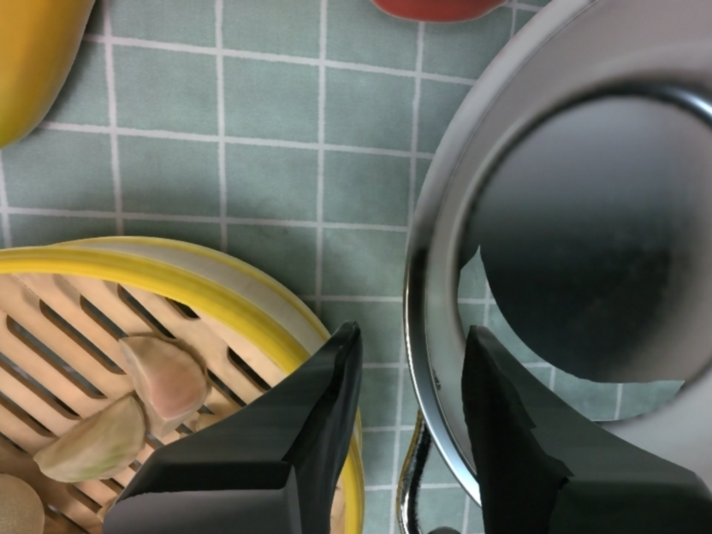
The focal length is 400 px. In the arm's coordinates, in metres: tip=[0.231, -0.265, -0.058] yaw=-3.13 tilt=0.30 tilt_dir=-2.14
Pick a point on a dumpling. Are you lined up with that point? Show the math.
Dumpling: at (99, 459)
Where the gripper would land: (403, 316)
Offset right in the image ≈ -0.124 m
Offset up in the image ≈ -0.071 m
Image right, in the arm's axes = (cos(yaw), sin(yaw)) = (cos(-3.13), sin(-3.13)) = (-1.000, -0.012)
Image up, in the arm's axes = (-sin(yaw), cos(yaw)) = (0.012, -1.000)
Move = offset right × image right + offset up × image up = -0.124 × (-1.000, -0.012) + (-0.071) × (0.012, -1.000) = (0.123, 0.072) m
Goal = tip + move = (0.231, -0.265) + (0.123, 0.072) = (0.354, -0.193) m
Length of the move = √(0.123² + 0.072²) = 0.143 m
Lined up (within 0.02 m)? 0.143 ≥ 0.02, so no
